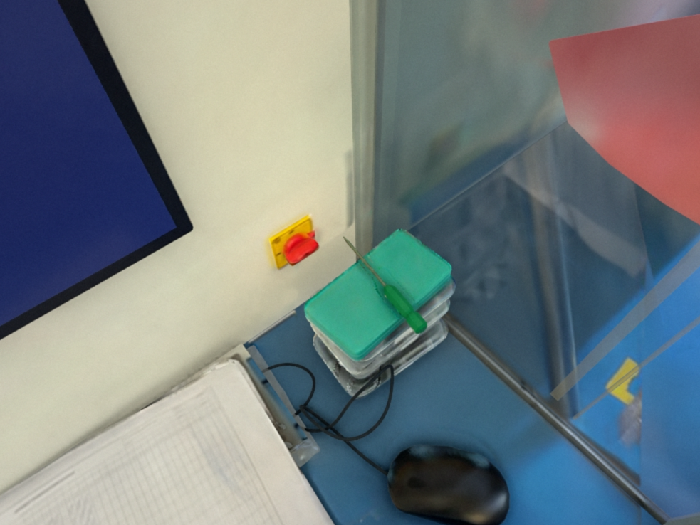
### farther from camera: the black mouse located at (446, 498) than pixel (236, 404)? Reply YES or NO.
NO

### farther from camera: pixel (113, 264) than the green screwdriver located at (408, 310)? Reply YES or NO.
NO

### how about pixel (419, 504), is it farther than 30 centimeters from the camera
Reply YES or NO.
YES

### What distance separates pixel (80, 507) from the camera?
42.1 centimeters

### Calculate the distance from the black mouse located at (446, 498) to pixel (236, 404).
22.1 centimeters

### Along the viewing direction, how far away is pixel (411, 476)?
42.5 centimeters

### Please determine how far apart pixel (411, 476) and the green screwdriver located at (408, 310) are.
15.6 centimeters

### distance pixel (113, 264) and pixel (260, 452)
23.4 centimeters

